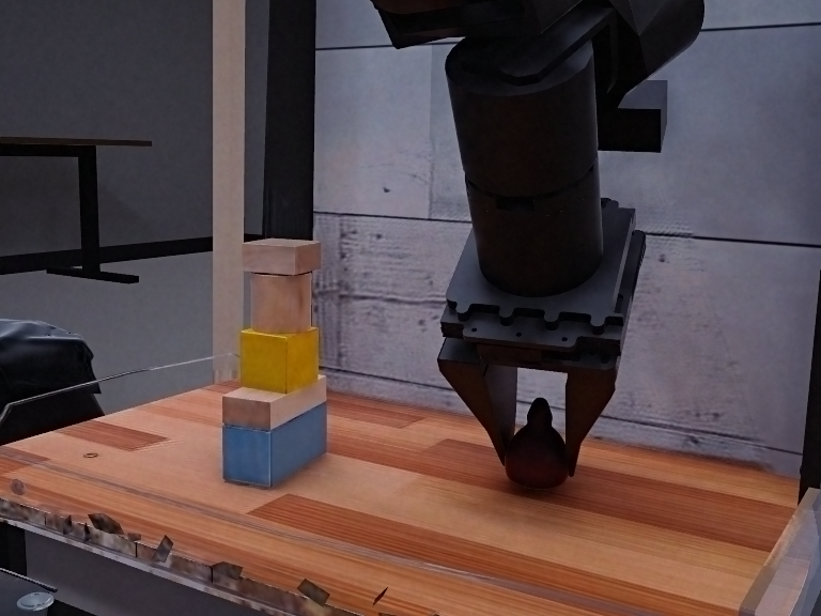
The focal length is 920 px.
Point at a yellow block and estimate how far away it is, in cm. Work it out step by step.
Pixel: (263, 360)
Opposite edges: (240, 360), (318, 360)
Size in the image = 318 - 240 = 78 px
Physical size ≈ 4.0 cm
Distance = focal length · physical size / size in the image = 920 · 4.0 / 78 = 47.2 cm
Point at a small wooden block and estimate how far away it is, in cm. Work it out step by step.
Pixel: (283, 255)
Opposite edges: (241, 256), (320, 256)
Size in the image = 320 - 241 = 79 px
Physical size ≈ 4.0 cm
Distance = focal length · physical size / size in the image = 920 · 4.0 / 79 = 46.6 cm
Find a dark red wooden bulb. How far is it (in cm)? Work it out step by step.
Pixel: (537, 445)
Opposite edges: (529, 409), (539, 489)
Size in the image = √((539 - 529)² + (489 - 409)²) = 81 px
Physical size ≈ 3.9 cm
Distance = focal length · physical size / size in the image = 920 · 3.9 / 81 = 44.3 cm
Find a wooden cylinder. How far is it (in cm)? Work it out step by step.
Pixel: (287, 314)
Opposite edges: (251, 302), (311, 302)
Size in the image = 311 - 251 = 60 px
Physical size ≈ 2.9 cm
Distance = focal length · physical size / size in the image = 920 · 2.9 / 60 = 44.5 cm
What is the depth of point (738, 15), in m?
0.469
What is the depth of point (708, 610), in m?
0.338
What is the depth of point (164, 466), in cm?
47.7
